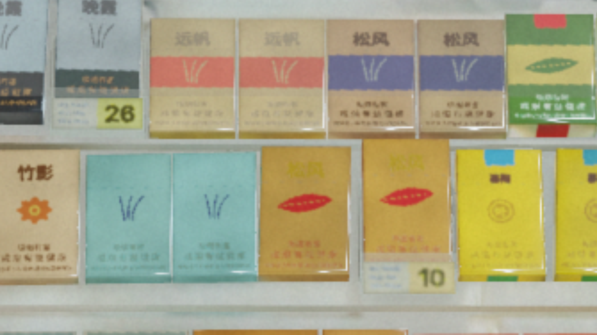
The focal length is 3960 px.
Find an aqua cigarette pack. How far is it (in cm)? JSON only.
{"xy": [225, 202], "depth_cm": 241.5}
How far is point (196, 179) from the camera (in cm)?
242.1
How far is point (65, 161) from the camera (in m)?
2.423
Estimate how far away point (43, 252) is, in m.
2.397
